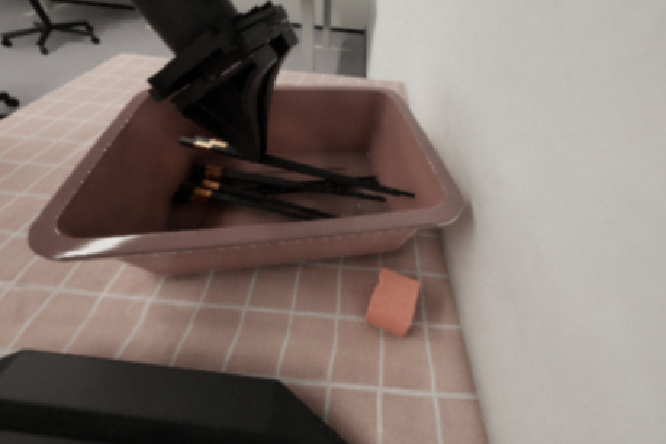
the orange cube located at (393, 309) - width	0.033m
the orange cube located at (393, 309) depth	0.209m
